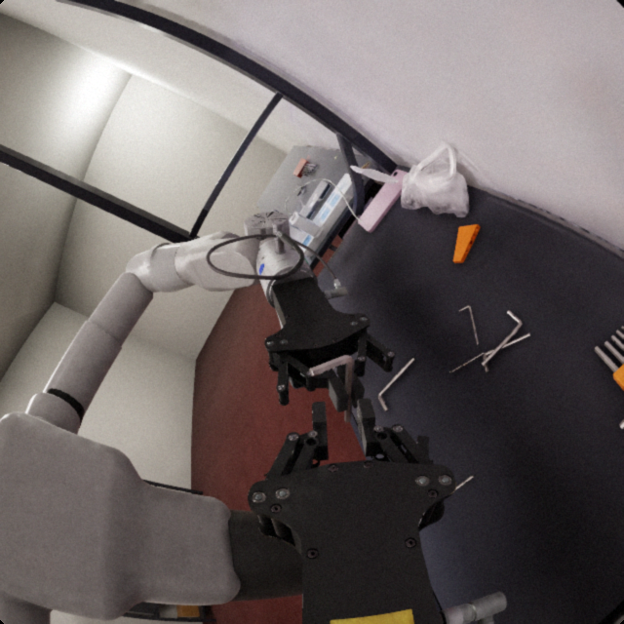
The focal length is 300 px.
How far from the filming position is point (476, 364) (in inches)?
12.28

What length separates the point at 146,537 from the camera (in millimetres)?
268

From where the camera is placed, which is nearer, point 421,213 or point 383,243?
point 421,213

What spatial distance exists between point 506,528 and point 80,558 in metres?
0.449

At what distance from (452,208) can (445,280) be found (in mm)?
115

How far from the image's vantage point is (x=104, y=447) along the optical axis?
1.063 ft

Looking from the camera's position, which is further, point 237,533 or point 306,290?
point 237,533

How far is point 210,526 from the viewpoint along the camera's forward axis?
1.110ft

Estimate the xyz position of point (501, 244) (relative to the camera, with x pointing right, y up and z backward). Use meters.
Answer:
(0.247, 0.088, -0.333)

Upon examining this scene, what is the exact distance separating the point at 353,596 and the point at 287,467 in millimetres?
73

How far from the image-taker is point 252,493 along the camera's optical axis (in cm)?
11.0

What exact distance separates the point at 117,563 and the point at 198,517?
0.475 ft

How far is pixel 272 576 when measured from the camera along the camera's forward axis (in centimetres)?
32.5

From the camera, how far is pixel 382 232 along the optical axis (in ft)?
1.853

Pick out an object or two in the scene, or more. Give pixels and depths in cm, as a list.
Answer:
- grey power bank [313,205]: 87.6 cm
- hex key holder [462,248]: 37.7 cm
- white plastic bag [442,183]: 39.2 cm

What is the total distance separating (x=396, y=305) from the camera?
0.462m

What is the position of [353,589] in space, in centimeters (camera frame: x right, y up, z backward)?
(1.4, -9.1, -6.9)
